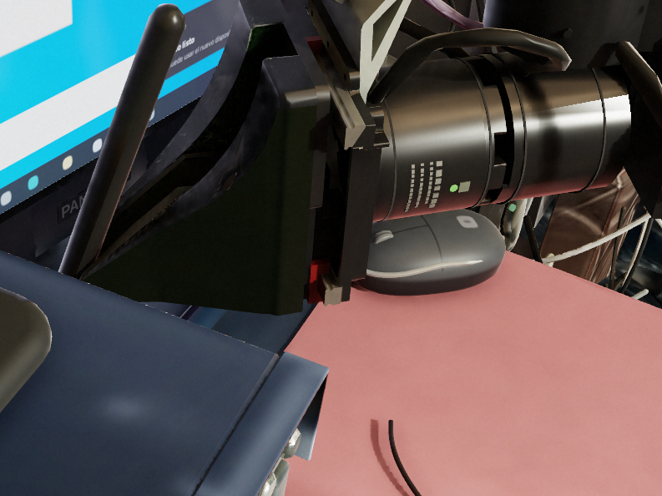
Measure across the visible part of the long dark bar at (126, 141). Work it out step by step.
Real span ≈ 1.2 cm
Opposite edges: (106, 134), (139, 146)
Span in pixels = √((139 - 106)² + (146 - 134)²) = 35 px
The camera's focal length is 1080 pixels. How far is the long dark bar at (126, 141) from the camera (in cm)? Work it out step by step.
Depth = focal length · real span / span in pixels = 1080 · 1.2 / 35 = 37.0 cm
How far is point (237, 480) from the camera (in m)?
0.189
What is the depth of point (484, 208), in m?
0.760
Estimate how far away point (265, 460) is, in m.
0.193
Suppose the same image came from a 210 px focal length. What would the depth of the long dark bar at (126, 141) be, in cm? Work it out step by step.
Depth = focal length · real span / span in pixels = 210 · 1.2 / 35 = 7.2 cm
